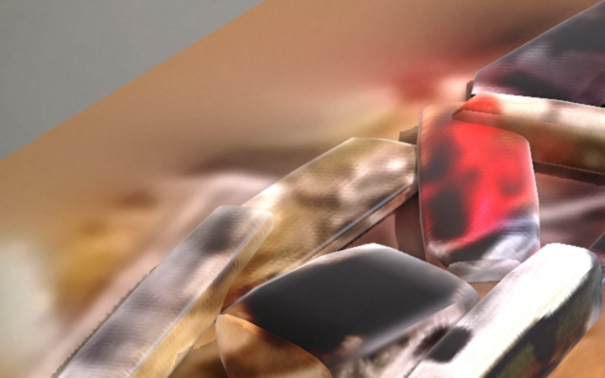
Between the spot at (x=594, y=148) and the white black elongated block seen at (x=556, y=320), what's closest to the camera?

The white black elongated block seen at (x=556, y=320)

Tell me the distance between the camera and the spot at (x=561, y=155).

84.6 cm

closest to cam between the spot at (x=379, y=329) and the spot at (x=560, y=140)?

The spot at (x=379, y=329)

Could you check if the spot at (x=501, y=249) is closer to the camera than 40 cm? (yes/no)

No

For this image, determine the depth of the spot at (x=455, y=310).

69.9 cm

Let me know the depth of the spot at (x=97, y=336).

71.0 cm

